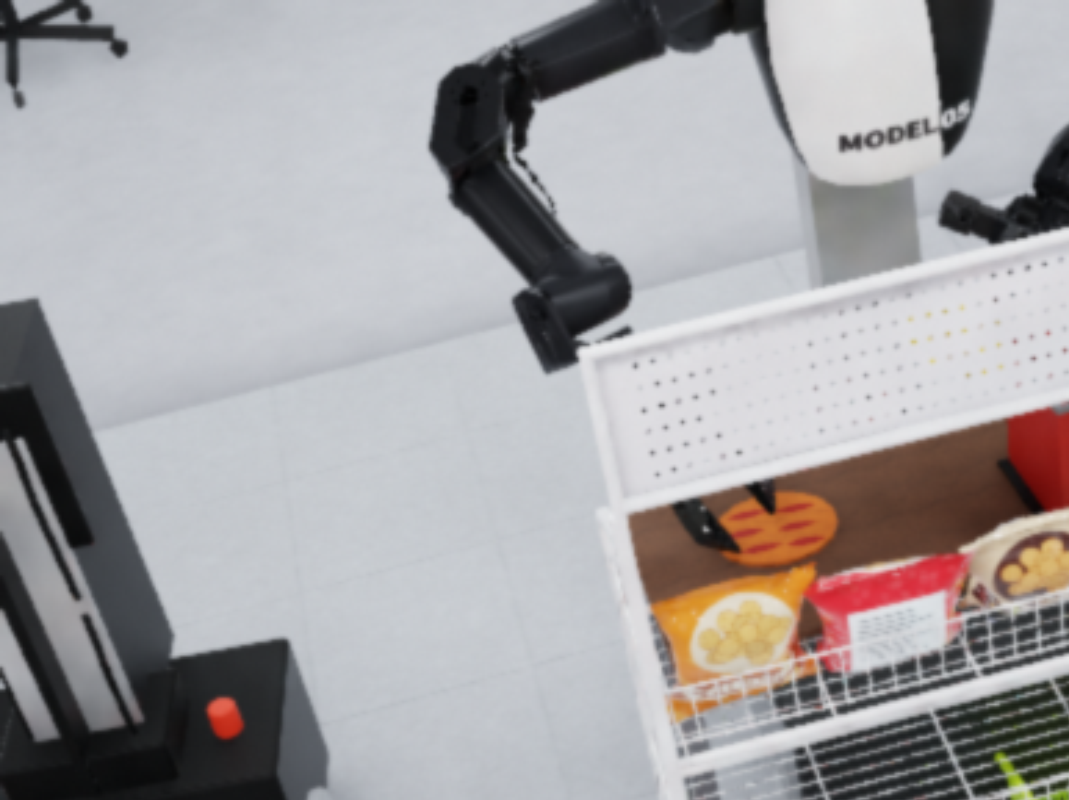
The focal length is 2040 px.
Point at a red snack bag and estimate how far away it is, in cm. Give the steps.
Pixel: (901, 582)
Edge pixels: (819, 614), (966, 578)
Apparent span = sqrt((966 - 819)^2 + (614 - 578)^2) = 151 px
Actual span: about 15.7 cm
Depth = focal length * actual span / apparent span = 2040 * 15.7 / 151 = 212.1 cm
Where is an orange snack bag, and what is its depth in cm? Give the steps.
Pixel: (746, 638)
Edge pixels: (670, 642), (799, 610)
Apparent span = sqrt((799 - 670)^2 + (642 - 610)^2) = 133 px
Actual span: about 13.7 cm
Depth = focal length * actual span / apparent span = 2040 * 13.7 / 133 = 210.1 cm
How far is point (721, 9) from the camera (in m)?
2.414
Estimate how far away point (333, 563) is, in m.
3.986
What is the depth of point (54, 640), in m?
2.985
